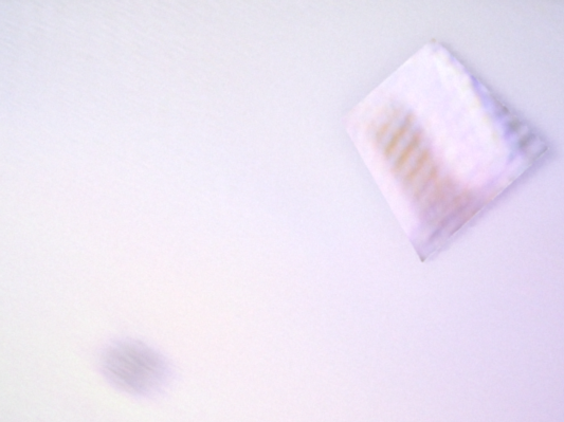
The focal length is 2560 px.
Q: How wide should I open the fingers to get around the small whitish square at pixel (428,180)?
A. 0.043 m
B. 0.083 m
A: A
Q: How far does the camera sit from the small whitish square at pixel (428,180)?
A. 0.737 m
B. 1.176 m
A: A
